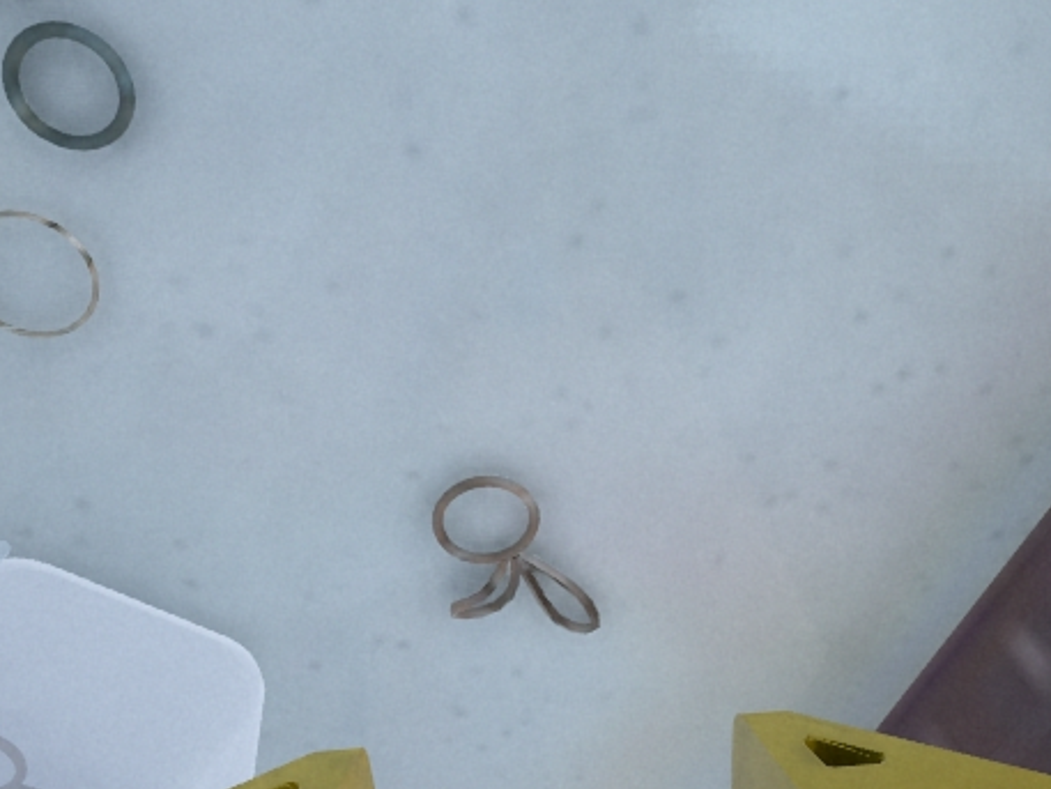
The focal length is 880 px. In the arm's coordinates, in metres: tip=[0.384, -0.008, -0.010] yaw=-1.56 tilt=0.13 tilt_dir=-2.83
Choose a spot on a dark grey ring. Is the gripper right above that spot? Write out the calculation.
Dark grey ring: at (8, 63)
Where the gripper would land: (508, 410)
Offset right in the image ≈ -0.061 m
Offset up in the image ≈ 0.063 m
Image right, in the arm's axes = (cos(yaw), sin(yaw)) = (cos(-1.56), sin(-1.56)) = (0.011, -1.000)
Image up, in the arm's axes = (-sin(yaw), cos(yaw)) = (1.000, 0.011)
Move = offset right × image right + offset up × image up = -0.061 × (0.011, -1.000) + 0.063 × (1.000, 0.011) = (0.062, 0.062) m
Goal = tip + move = (0.384, -0.008) + (0.062, 0.062) = (0.446, 0.054) m
Length of the move = √(0.062² + 0.062²) = 0.088 m
Lined up (within 0.02 m)? 0.088 ≥ 0.02, so no
